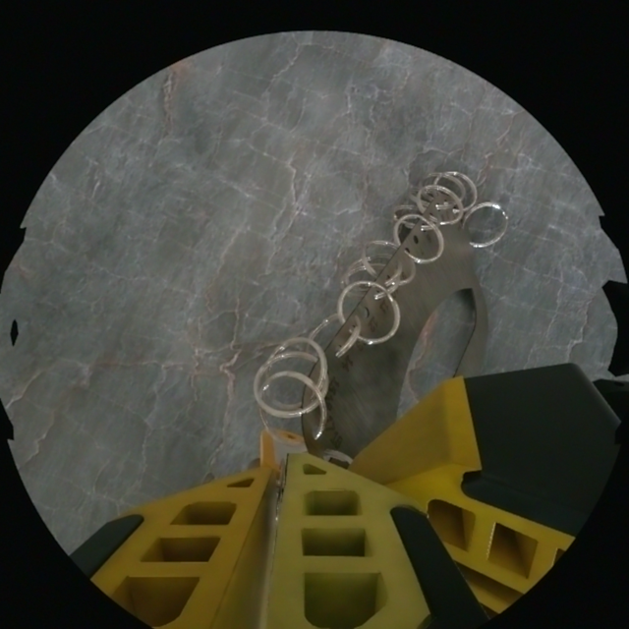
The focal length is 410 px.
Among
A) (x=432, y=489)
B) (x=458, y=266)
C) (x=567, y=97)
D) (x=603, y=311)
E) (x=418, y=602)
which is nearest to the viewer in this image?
(x=567, y=97)

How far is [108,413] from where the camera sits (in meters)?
0.20

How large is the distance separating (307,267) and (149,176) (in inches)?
3.41

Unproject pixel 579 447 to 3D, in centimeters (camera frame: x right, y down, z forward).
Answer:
(5.3, 2.7, 8.1)

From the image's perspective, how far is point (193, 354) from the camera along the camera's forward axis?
7.99 inches

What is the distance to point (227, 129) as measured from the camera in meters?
0.20

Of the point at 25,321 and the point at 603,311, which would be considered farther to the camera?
the point at 603,311

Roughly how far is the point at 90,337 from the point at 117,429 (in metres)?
0.05

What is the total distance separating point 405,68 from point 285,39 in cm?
6.1

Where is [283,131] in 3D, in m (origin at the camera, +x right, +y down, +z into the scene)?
(-0.015, -0.090, 0.200)

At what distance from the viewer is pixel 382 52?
20.3 centimetres

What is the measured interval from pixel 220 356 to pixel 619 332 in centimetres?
20.0

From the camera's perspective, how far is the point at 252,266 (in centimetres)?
20.3

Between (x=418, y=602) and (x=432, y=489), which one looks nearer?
(x=418, y=602)

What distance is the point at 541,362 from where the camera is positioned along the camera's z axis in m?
0.22

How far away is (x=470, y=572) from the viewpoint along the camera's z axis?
9.0cm

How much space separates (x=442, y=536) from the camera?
0.290 feet
